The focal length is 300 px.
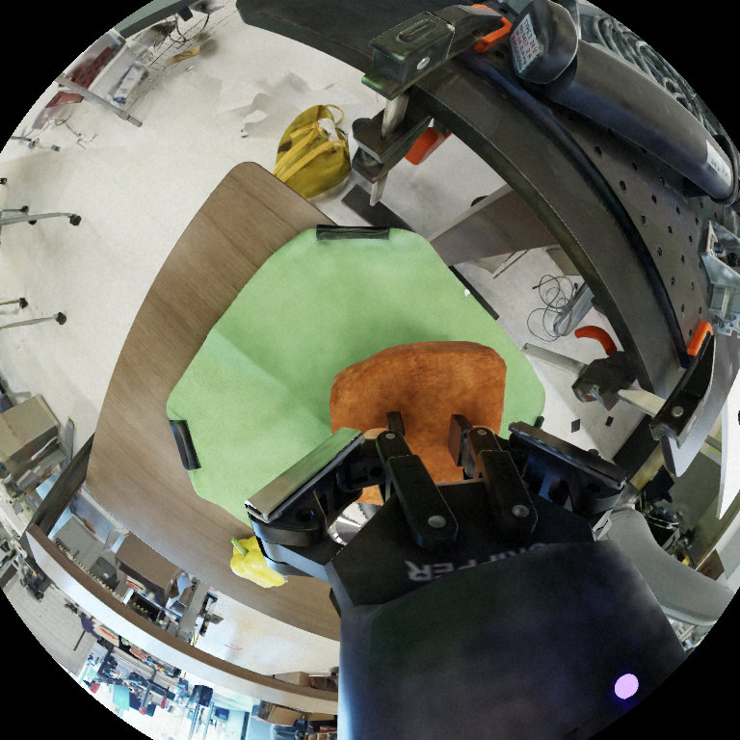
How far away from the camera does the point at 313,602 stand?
0.302m

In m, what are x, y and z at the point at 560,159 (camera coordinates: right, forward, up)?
(0.106, 0.111, 0.117)

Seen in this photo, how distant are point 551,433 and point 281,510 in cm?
125.0

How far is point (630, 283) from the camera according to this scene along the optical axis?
0.130 metres

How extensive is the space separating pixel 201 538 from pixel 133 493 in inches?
3.88

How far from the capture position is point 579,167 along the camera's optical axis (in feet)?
0.362

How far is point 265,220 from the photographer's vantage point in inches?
7.22

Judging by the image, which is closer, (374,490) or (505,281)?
(374,490)

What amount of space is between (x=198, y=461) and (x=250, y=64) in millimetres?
1317

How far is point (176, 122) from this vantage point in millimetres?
659

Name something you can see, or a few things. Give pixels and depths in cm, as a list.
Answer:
- black cylinder (568, 100): 7.7 cm

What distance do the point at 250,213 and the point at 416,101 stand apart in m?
0.136

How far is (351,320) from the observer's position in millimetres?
201

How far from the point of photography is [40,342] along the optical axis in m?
0.852

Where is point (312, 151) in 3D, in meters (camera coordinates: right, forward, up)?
(-0.157, 0.647, 0.599)

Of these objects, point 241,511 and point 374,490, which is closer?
point 374,490

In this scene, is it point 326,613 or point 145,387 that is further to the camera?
point 326,613

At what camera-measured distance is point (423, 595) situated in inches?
1.52
